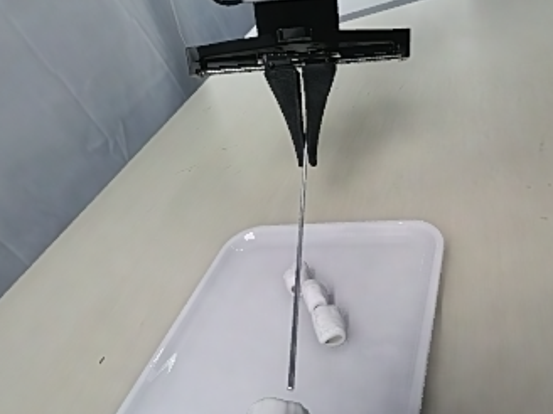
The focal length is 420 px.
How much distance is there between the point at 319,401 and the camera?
226mm

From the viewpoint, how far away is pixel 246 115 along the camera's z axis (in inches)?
26.24

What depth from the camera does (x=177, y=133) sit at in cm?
71.1

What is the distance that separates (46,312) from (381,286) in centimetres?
33.7

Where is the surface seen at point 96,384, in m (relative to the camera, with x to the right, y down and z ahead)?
(-0.136, 0.138, 0.315)

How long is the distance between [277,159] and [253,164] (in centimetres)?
3.1

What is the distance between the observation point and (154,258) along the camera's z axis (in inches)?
17.01

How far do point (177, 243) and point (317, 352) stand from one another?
0.230 meters

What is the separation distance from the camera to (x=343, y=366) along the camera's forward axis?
0.786ft

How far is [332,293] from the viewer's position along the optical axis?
291 millimetres

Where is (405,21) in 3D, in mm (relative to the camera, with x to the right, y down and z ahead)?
(229, -313, 760)

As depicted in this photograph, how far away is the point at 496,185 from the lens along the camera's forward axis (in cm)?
33.1

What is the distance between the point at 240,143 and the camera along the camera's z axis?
58.8cm

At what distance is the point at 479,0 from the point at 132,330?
723 millimetres

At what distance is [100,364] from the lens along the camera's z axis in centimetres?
33.2

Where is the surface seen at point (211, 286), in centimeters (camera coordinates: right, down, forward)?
(-5.2, 6.9, 34.6)
